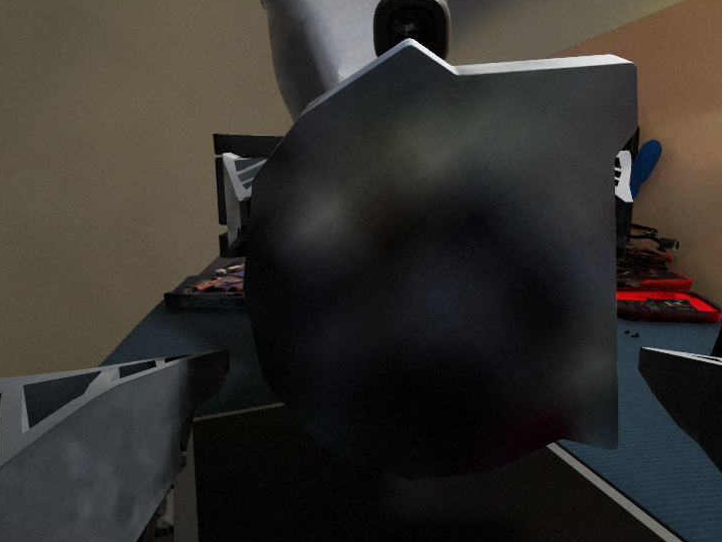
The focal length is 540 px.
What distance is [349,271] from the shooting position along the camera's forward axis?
9.8 centimetres

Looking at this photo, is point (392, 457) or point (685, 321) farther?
point (685, 321)

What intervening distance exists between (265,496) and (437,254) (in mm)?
201

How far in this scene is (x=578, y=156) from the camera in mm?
91

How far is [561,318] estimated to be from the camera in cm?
9.8

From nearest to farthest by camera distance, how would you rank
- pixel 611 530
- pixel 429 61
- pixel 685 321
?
pixel 429 61 → pixel 611 530 → pixel 685 321

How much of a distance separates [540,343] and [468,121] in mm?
43

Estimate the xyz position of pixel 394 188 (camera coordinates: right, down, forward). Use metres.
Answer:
(0.006, -0.015, 0.095)

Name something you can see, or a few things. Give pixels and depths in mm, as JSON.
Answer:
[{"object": "dark blue tool handle", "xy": [651, 151], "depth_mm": 630}]

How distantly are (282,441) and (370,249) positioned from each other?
0.761 ft

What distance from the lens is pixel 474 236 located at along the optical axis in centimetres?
9.5

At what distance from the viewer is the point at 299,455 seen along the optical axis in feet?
0.95

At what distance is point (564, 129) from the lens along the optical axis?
90 mm

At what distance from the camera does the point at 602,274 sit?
0.313ft

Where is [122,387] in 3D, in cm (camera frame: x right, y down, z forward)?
(-2.9, 1.4, 6.8)

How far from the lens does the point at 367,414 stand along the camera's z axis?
0.10 meters

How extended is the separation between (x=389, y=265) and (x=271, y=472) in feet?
0.69

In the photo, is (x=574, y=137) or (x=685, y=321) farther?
(x=685, y=321)
